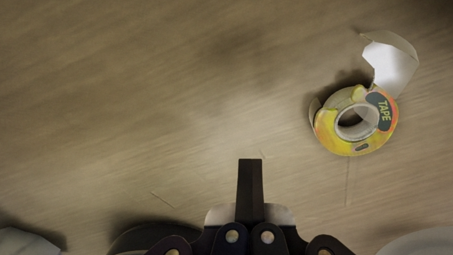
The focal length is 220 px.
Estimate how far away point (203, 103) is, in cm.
15.9
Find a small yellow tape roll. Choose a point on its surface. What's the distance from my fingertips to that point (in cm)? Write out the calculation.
Where the fingertips would meet: at (250, 174), depth: about 12.2 cm
Small yellow tape roll: at (384, 92), depth: about 13.4 cm
Forward = object depth - fingertip depth = 13.4 - 12.2 = 1.2 cm
Right of the fingertips: about 8.0 cm
Down from the fingertips: about -4.5 cm
Total distance = sqrt(forward^2 + right^2 + down^2) = sqrt(1.2^2 + 8.0^2 + (-4.5)^2) = 9.3 cm
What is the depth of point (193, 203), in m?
0.21
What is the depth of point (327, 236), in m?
0.08
